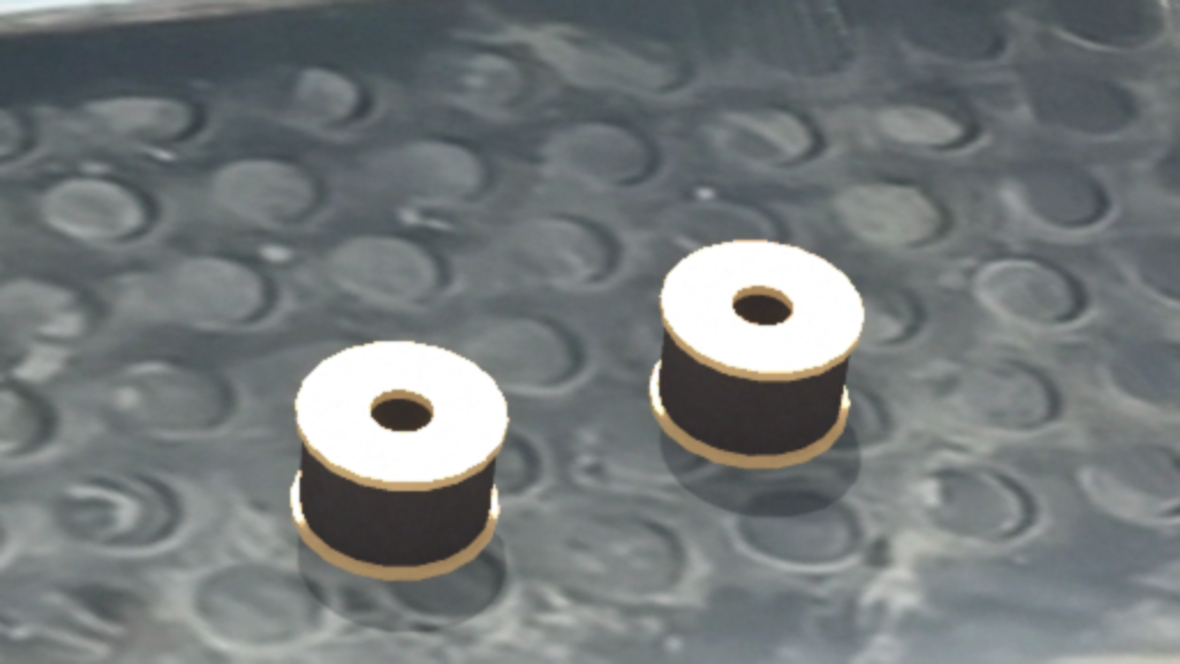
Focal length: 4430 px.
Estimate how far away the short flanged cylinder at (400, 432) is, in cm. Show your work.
Physical size: about 3.1 cm
Edge pixels: (392, 580), (405, 341)
Size in pixels = sqrt((405 - 392)^2 + (580 - 341)^2) = 239 px
Distance = focal length * physical size / size in pixels = 4430 * 3.1 / 239 = 57.5 cm
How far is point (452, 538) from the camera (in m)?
0.54
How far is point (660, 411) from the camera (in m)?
0.57
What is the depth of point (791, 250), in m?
0.57
